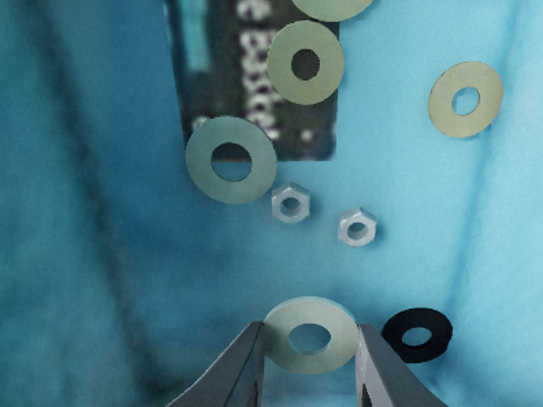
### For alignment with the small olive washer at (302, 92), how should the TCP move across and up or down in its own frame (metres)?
left 0.002 metres and up 0.059 metres

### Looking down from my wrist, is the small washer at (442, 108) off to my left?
nope

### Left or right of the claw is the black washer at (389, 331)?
right

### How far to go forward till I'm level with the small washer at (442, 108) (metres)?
~0.021 metres

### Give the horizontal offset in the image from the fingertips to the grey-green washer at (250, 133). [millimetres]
left 15 millimetres

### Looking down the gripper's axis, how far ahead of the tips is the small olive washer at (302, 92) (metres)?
~0.021 metres

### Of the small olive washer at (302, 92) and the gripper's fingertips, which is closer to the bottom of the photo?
the gripper's fingertips

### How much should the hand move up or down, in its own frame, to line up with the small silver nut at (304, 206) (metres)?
up 0.030 metres

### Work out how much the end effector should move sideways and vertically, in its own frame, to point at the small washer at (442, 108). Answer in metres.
right 0.032 metres and up 0.055 metres

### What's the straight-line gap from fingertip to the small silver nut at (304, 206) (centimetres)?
~3.5 centimetres

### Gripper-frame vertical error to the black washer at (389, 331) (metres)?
down 0.017 metres

